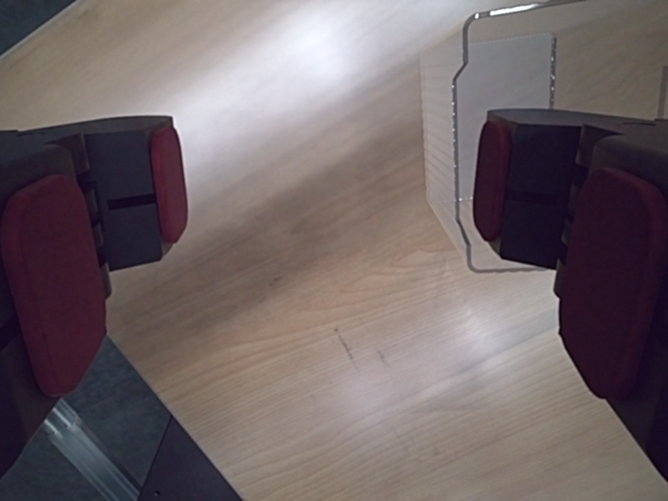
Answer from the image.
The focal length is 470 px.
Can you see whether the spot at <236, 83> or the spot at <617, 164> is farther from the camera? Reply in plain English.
The spot at <236, 83>.
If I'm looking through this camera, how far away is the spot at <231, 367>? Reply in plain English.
That's 35.2 centimeters.
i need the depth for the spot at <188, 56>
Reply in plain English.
About 27.8 centimeters.
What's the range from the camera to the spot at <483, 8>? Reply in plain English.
Looks like 27.5 centimeters.
